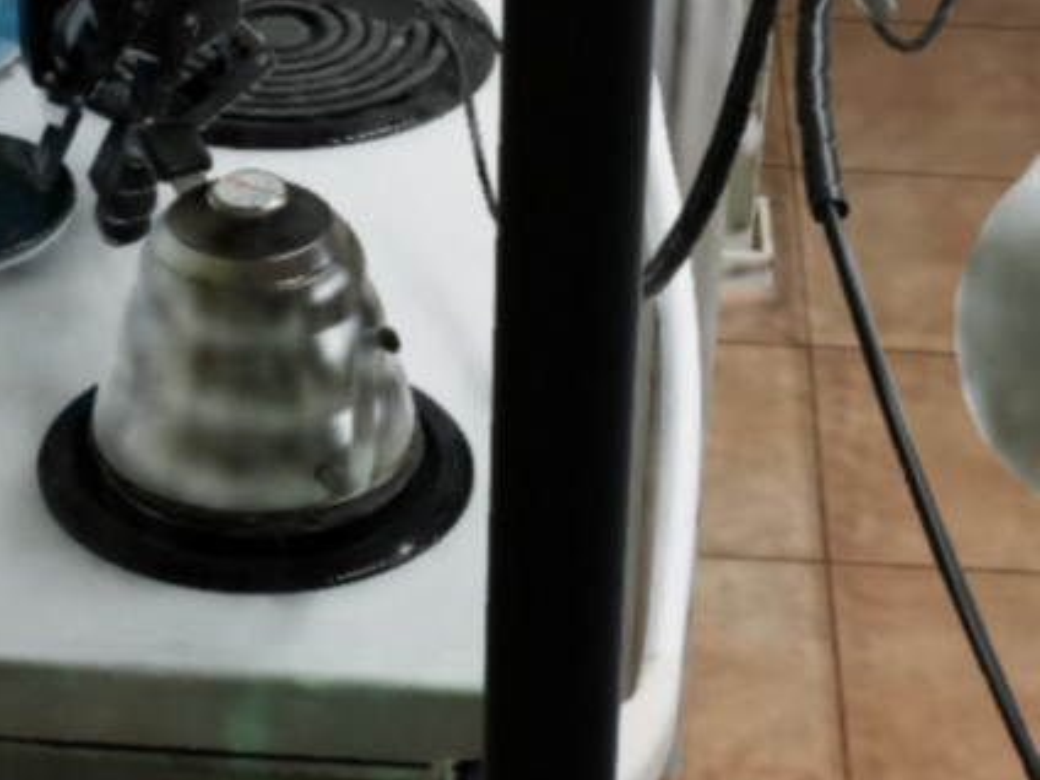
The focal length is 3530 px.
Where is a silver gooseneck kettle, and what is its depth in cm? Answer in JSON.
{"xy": [312, 371], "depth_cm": 148.3}
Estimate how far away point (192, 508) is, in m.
1.50
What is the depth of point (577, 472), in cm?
72.4
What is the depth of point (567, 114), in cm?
68.2
